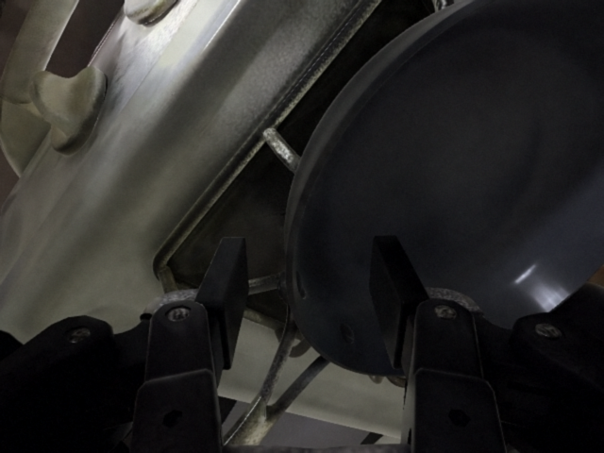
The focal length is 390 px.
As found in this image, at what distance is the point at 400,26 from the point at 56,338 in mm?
210

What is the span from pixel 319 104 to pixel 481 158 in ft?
0.311

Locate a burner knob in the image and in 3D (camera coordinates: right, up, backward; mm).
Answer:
(63, 102), at (-130, 68, -213)

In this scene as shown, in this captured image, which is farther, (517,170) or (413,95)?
(517,170)

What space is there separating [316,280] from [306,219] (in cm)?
4.0

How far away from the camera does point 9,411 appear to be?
0.062 metres

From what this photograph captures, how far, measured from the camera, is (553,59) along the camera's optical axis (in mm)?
188

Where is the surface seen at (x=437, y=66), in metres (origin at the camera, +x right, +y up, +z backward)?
(0.060, 0.071, -0.174)

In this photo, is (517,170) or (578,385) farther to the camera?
(517,170)

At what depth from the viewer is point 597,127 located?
21.3 centimetres

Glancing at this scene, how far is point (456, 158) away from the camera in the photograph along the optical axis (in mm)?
209

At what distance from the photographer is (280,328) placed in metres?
0.288

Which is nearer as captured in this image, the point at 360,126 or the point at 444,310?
the point at 444,310

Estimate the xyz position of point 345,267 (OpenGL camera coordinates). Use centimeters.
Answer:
(2.5, -2.4, -22.5)

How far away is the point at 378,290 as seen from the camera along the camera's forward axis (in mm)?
116

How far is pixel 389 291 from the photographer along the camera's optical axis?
0.103 meters

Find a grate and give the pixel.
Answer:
(320, 59)

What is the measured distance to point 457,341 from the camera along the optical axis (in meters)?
0.074

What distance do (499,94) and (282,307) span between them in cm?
19.6
